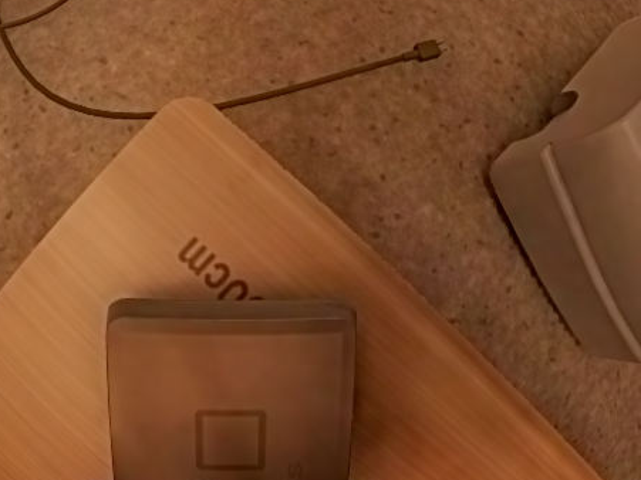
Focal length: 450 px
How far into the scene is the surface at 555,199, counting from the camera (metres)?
I'd estimate 0.497 metres.
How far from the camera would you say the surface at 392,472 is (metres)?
Approximately 0.136 metres.
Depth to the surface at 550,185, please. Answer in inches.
Roughly 19.4 inches.
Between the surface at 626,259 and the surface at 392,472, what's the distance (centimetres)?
Roughly 46.0 centimetres.
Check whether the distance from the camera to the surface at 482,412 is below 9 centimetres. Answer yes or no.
No.
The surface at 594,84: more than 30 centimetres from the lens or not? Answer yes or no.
Yes.
